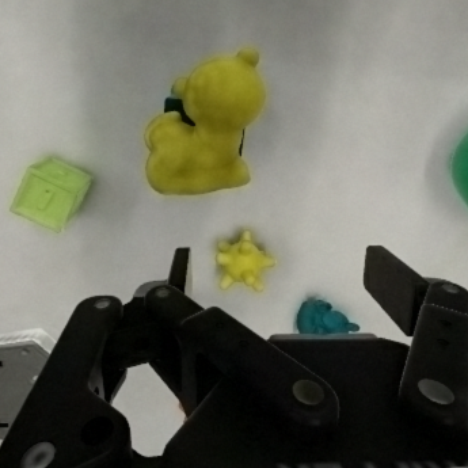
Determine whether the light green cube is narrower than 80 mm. yes
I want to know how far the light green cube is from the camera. 339 mm
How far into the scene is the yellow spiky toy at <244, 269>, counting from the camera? 378 mm
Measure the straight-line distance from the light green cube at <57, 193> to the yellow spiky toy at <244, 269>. 216 mm
